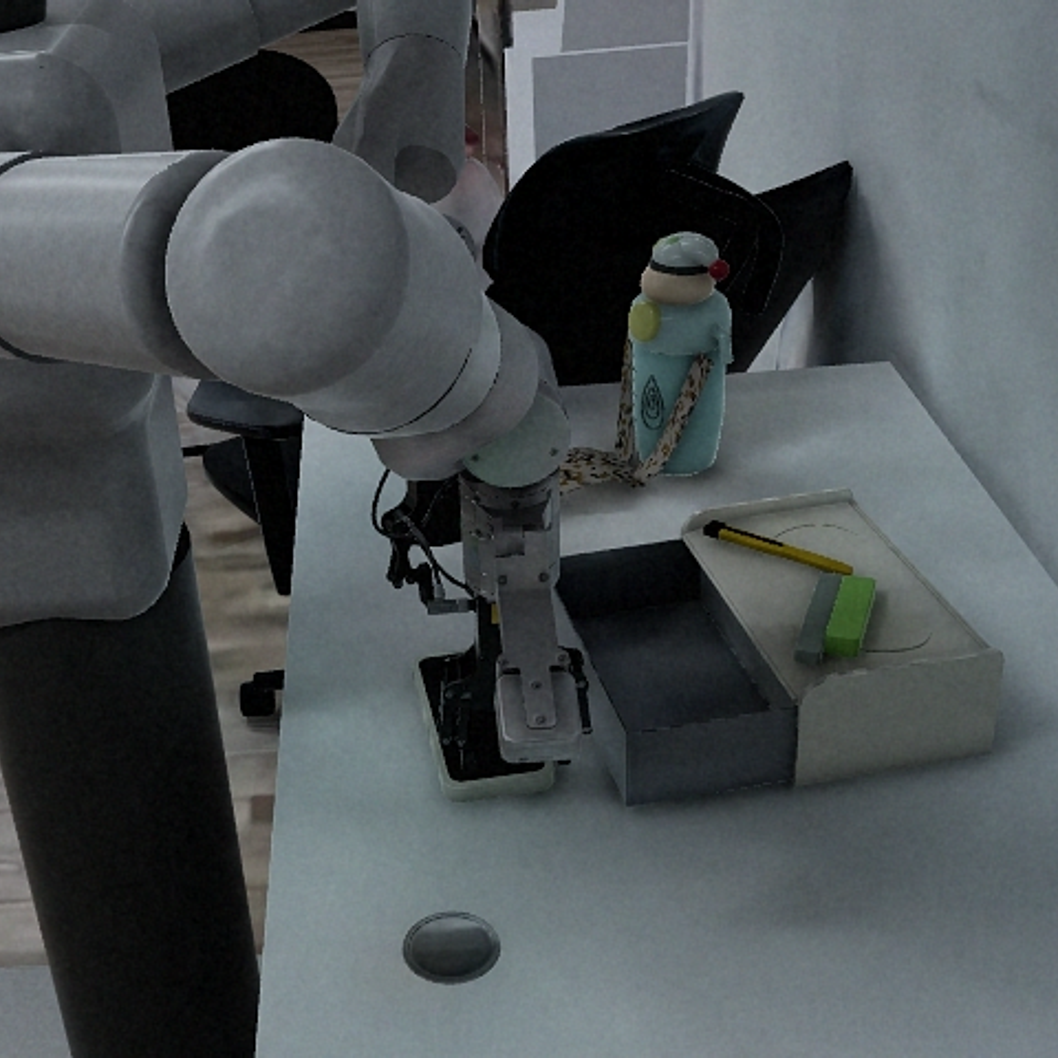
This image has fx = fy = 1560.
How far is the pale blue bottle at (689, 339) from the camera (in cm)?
141.2
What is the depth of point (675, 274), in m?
1.330
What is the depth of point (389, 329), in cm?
51.5
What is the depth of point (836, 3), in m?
1.700
